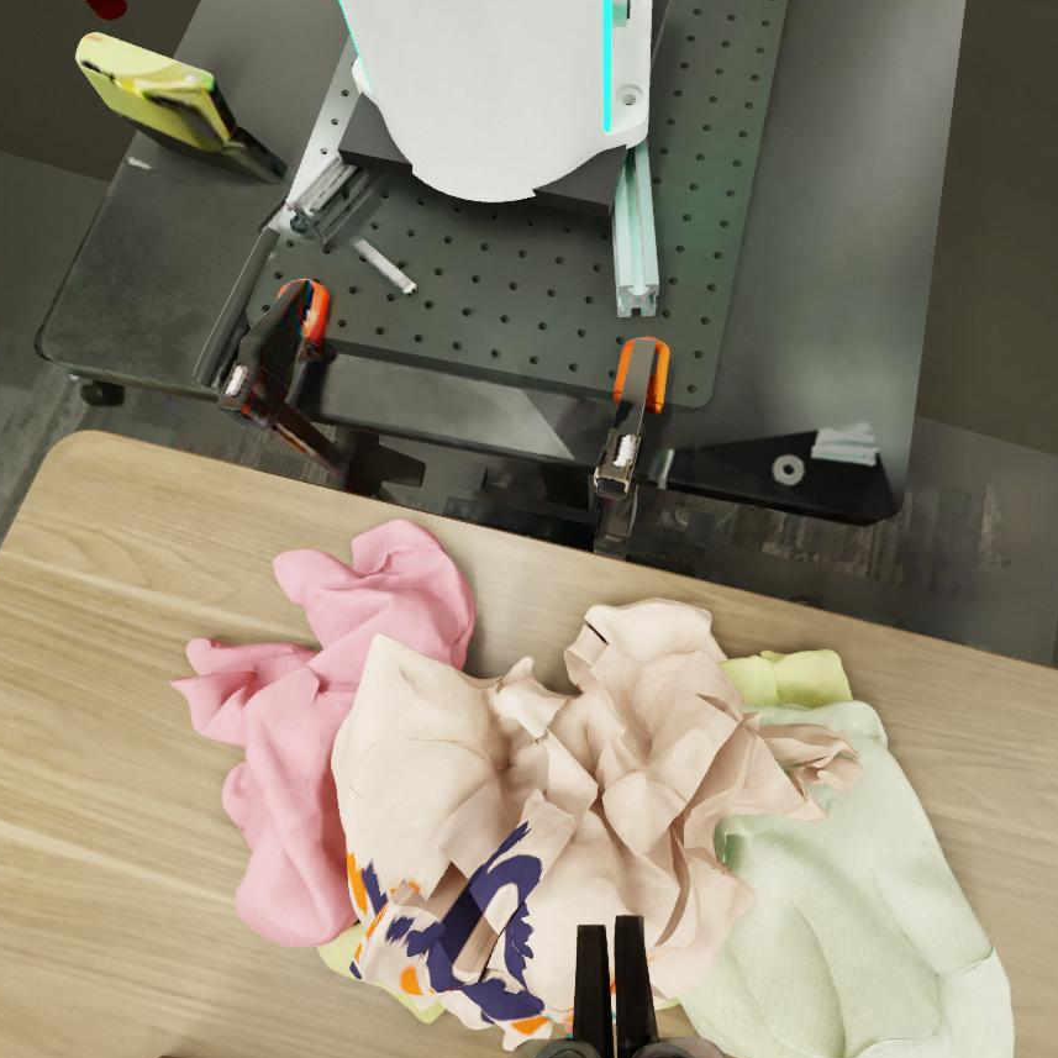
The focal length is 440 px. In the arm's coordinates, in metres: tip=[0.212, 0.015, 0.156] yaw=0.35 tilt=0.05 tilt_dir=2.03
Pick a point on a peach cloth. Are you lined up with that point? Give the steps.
Peach cloth: pixel (474, 903)
Where the gripper would land: (603, 838)
Error right in the image ≈ -0.054 m
Error up in the image ≈ -0.028 m
Image right, in the arm's axes = (cos(yaw), sin(yaw)) = (cos(0.35), sin(0.35)) = (0.939, 0.343)
Image up, in the arm's axes = (-sin(yaw), cos(yaw)) = (-0.343, 0.939)
Move = error right × image right + error up × image up = -0.054 × (0.939, 0.343) + (-0.028) × (-0.343, 0.939) = (-0.041, -0.045) m
Goal = tip + move = (0.212, 0.015) + (-0.041, -0.045) = (0.171, -0.030) m
Length of the move = √((-0.041)² + (-0.045)²) = 0.061 m
Lined up (within 0.02 m)? 0.061 ≥ 0.02, so no
